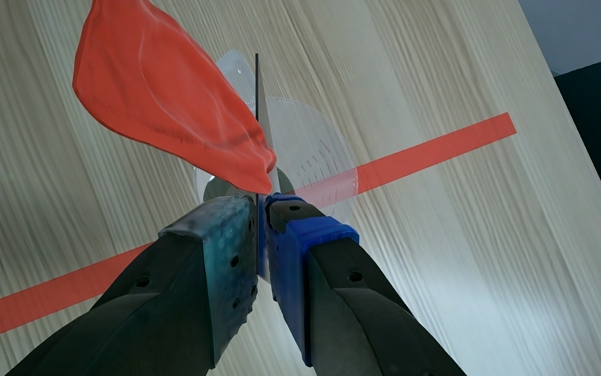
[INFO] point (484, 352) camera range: 409 mm
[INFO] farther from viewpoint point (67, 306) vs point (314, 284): Point (67, 306)
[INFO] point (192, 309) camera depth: 90 mm
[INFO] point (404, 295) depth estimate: 399 mm
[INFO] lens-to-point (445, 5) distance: 464 mm
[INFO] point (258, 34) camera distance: 408 mm
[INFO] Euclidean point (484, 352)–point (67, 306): 301 mm
